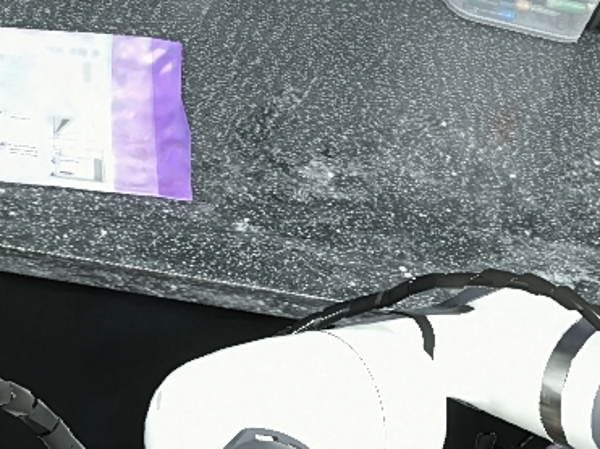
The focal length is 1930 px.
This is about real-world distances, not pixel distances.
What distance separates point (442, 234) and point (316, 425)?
646 mm

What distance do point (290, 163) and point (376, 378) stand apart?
615 mm

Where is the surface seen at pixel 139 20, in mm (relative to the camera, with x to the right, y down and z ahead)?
(-144, -185, 1739)

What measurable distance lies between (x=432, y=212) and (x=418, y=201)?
0.054 ft

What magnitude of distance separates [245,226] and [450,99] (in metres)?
0.26

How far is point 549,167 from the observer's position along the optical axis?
1.75m

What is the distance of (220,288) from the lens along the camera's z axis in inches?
63.06

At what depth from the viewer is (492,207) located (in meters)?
1.71

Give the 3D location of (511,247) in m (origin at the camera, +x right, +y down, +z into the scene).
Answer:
(0.185, 0.021, 1.685)

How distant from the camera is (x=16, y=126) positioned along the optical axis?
1636 mm

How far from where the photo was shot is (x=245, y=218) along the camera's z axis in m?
1.64

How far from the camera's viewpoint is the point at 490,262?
1670mm

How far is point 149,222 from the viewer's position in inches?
63.53

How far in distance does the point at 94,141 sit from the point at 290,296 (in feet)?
0.71

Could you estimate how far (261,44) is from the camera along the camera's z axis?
1755 millimetres

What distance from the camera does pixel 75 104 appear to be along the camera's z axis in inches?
65.47

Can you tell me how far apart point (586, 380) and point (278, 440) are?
1.035 ft

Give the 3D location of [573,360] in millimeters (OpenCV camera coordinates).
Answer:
(178, 89, 1257)
